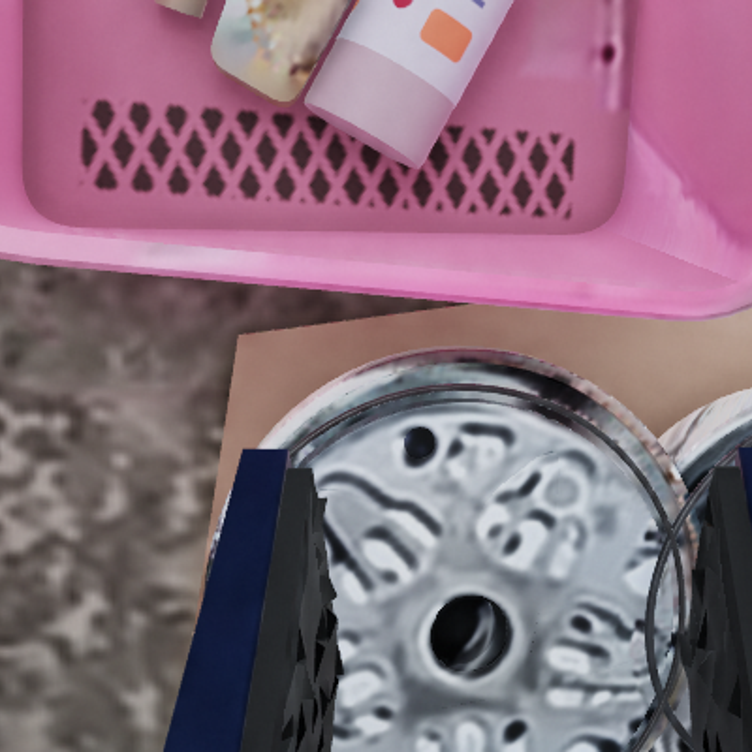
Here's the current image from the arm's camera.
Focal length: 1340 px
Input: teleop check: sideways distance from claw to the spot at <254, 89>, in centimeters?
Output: left by 7.2
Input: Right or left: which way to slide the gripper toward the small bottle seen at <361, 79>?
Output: left
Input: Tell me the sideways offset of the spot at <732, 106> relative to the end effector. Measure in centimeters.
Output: right by 5.6
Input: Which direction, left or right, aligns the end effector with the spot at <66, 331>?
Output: left
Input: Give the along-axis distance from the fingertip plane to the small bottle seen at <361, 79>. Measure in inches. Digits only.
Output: 10.0
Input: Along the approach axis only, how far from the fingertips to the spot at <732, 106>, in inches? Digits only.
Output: 8.5
